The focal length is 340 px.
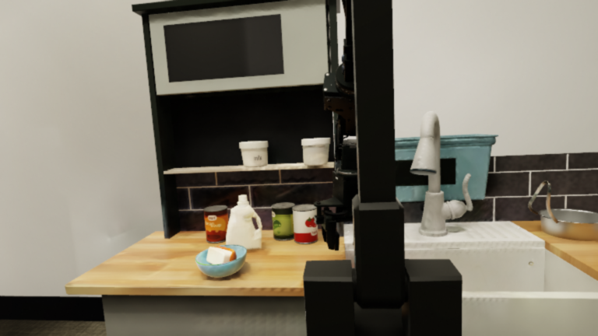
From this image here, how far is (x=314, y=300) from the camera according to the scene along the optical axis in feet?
0.674

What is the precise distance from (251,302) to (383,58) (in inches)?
15.15

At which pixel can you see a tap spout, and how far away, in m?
(431, 132), 0.513 m

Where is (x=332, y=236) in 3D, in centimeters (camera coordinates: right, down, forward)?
(4.4, 9.2, 45.5)

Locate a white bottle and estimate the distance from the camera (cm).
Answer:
[237,235], 56.3 cm

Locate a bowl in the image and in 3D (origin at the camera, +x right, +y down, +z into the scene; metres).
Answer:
(210, 271), at (-0.118, 0.139, 0.458)

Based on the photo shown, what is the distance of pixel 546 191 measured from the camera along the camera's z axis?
0.643m

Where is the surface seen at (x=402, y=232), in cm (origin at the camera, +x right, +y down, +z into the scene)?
(5.9, 3.6, 19.4)

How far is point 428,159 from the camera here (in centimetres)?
50.0

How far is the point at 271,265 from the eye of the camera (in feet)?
1.666

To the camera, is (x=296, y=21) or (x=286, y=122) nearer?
(x=296, y=21)

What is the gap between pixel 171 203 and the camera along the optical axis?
676 mm

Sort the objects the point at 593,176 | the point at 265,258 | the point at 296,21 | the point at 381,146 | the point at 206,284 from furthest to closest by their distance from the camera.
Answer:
1. the point at 593,176
2. the point at 296,21
3. the point at 265,258
4. the point at 206,284
5. the point at 381,146

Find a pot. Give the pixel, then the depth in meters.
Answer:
(560, 222), 0.550 meters

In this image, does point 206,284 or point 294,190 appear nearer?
point 206,284

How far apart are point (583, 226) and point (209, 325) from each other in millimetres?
583

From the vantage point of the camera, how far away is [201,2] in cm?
58.7

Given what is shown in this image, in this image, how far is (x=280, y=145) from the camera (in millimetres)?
670

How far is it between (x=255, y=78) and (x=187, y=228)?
0.338 meters

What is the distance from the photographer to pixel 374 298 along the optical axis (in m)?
0.200

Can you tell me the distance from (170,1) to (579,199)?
0.824m
